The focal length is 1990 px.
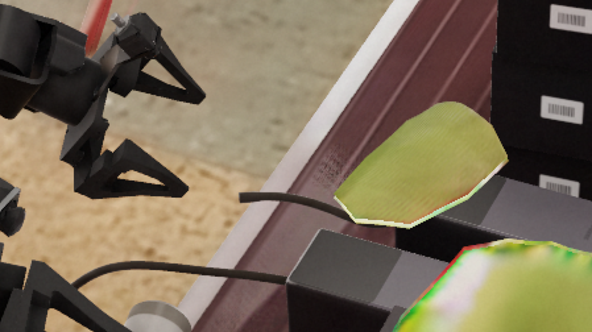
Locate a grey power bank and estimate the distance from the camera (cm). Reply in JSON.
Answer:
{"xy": [332, 282], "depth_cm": 115.4}

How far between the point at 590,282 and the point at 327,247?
585mm

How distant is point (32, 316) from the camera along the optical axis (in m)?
1.021

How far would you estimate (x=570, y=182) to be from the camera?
1294mm

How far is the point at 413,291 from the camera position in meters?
1.146

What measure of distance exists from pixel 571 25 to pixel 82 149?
0.559 metres

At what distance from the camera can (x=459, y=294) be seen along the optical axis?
1.891 feet

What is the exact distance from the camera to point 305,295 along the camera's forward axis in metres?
1.157

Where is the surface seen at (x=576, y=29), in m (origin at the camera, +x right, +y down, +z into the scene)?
(0.169, -0.082, 1.197)

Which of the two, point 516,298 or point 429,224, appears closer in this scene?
point 516,298

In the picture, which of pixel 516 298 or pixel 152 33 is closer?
pixel 516 298

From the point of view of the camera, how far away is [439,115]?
636mm

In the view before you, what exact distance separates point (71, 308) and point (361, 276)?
197 mm

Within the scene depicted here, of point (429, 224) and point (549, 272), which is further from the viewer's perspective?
point (429, 224)

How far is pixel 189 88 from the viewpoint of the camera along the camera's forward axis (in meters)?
1.695

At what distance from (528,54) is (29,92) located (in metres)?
0.512

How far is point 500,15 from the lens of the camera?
3.961 ft

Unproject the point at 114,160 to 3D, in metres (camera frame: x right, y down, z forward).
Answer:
(-0.145, -0.005, 1.597)
